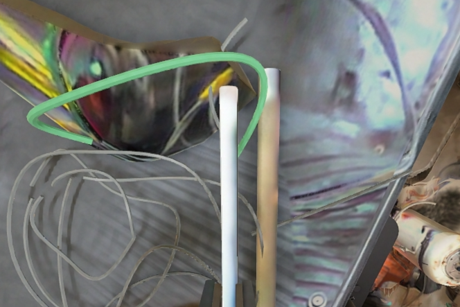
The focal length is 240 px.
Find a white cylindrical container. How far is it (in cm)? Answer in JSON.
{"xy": [449, 251], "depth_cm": 89.0}
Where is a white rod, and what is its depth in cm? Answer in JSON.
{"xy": [229, 239], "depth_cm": 10.9}
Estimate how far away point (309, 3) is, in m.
0.158
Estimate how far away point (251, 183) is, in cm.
17.9
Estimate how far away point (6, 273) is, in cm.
19.2
